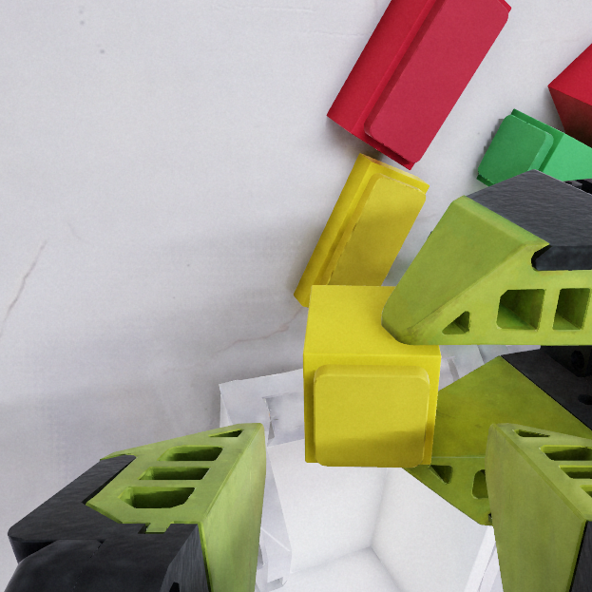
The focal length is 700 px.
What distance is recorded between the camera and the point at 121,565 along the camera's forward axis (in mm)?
83

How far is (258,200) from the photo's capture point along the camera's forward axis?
267 mm

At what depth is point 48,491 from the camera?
0.962 ft

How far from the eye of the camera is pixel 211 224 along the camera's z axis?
0.866 feet

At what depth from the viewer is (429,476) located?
177mm

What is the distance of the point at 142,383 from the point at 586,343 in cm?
18.4

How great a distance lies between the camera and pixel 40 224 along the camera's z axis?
238mm

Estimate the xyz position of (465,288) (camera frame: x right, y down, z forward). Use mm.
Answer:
(38, -1, 155)

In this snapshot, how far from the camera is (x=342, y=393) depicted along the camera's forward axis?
0.515 ft

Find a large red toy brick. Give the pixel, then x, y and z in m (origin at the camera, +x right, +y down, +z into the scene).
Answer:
[424, 64], at (0.044, -0.076, 0.240)

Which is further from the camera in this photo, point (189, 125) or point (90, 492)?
point (189, 125)

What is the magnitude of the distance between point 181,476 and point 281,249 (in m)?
0.17

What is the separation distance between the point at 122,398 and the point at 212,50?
0.449 feet

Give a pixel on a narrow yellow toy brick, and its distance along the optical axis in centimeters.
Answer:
[362, 236], 27.7 centimeters

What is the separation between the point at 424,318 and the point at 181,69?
124mm

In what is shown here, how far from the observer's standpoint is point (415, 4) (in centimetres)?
23.9

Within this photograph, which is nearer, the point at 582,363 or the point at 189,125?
the point at 582,363

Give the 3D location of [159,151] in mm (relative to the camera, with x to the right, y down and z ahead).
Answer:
(-45, -47, 243)

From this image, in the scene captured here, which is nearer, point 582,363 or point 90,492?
point 90,492
